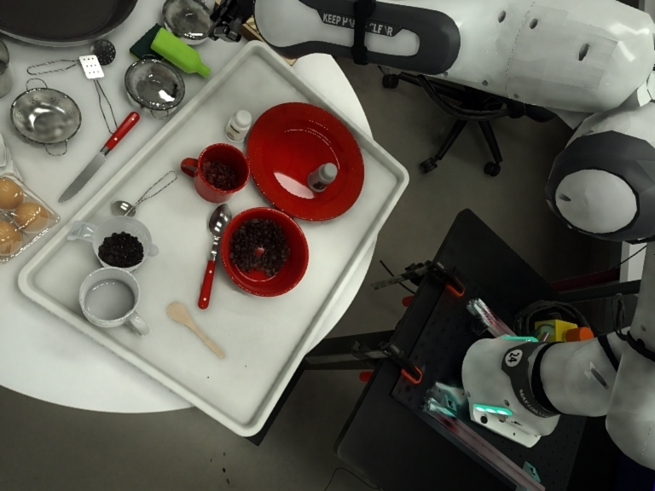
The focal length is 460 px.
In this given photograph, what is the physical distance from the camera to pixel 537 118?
1793 millimetres

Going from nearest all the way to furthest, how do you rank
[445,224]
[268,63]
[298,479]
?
[268,63]
[298,479]
[445,224]

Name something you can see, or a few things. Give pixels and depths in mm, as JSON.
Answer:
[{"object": "green bottle", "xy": [189, 63], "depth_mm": 875}, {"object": "red mug", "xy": [243, 173], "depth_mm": 832}, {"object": "small steel bowl", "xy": [46, 109], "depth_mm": 770}, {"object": "round lidded cookware", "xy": [156, 94], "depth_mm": 824}, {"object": "small shaker bottle", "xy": [231, 130], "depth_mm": 873}, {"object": "red bowl", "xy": [289, 279], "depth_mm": 850}]

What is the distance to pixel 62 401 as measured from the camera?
27.25 inches

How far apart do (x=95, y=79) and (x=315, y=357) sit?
727 millimetres

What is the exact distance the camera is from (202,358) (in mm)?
785

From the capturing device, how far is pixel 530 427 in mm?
828

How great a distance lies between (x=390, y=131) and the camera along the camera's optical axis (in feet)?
6.69

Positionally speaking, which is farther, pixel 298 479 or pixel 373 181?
pixel 298 479

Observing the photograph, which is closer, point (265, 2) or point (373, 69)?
point (265, 2)

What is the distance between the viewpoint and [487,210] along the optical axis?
2.18 m

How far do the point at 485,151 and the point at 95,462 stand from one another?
2.03 m

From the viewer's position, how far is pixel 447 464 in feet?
2.81

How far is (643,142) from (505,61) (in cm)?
14.4

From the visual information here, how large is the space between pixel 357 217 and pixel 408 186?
1.08m

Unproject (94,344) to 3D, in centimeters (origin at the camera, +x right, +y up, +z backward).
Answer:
(-36.7, -15.6, -72.7)

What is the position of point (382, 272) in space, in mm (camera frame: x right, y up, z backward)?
(220, -108, -1849)

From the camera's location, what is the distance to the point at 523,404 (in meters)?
0.76
